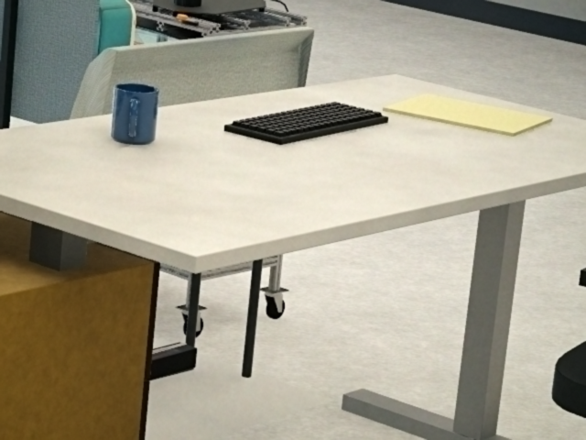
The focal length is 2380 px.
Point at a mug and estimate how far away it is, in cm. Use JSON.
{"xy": [135, 107], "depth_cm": 414.4}
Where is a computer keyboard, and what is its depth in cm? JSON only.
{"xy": [298, 123], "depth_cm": 441.3}
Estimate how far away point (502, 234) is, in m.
4.83
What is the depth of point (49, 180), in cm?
388.2
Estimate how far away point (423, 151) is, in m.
4.38
